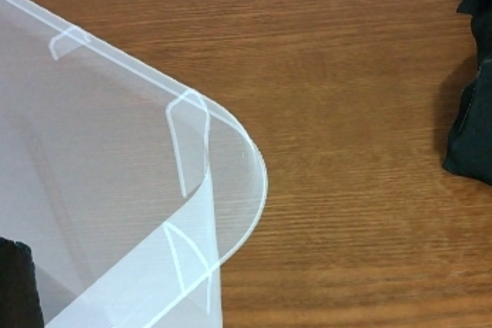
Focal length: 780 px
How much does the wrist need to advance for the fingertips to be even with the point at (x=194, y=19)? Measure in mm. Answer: 359
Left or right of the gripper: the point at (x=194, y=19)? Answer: left
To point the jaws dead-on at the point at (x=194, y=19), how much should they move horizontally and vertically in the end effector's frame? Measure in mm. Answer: 60 to the left and 27 down
